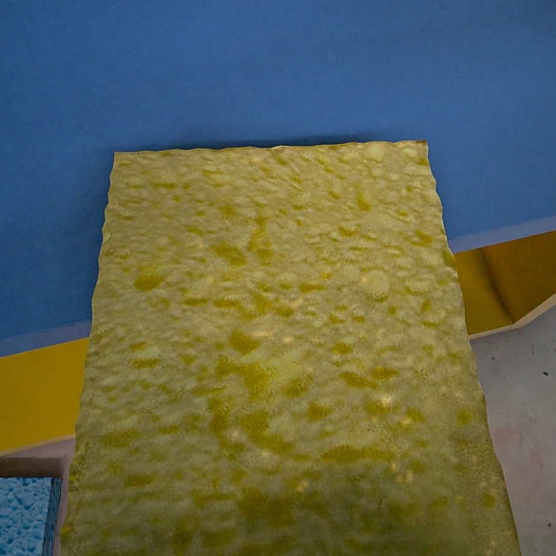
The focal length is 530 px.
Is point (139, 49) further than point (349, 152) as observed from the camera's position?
Yes

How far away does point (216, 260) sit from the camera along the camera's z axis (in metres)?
0.111

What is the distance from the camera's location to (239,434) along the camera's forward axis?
0.094 m

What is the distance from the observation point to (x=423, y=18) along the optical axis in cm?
17.9

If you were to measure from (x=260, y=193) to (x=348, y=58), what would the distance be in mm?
79

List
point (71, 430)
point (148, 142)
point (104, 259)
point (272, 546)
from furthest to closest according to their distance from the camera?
point (71, 430) → point (148, 142) → point (104, 259) → point (272, 546)

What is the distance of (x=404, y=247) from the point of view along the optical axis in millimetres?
112

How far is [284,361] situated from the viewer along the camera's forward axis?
0.330ft

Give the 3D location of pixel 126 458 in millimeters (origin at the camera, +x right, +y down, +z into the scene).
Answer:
(-26, 31, 92)

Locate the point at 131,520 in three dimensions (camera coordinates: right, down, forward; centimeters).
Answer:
(-2.4, 4.0, 8.8)

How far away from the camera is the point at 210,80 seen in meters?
0.167

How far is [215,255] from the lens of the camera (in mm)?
111

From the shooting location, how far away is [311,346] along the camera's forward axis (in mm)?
102

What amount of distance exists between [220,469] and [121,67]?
0.438 ft

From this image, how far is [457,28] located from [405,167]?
0.280 ft

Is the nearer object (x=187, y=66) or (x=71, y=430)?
(x=187, y=66)

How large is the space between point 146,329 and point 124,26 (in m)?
0.122

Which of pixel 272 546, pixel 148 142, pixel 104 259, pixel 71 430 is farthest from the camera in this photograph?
pixel 71 430

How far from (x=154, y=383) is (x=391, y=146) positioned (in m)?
0.077

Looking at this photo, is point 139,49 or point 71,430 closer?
point 139,49

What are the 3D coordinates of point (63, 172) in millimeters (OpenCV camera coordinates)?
(-62, -31, 152)

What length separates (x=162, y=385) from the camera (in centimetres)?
9.8
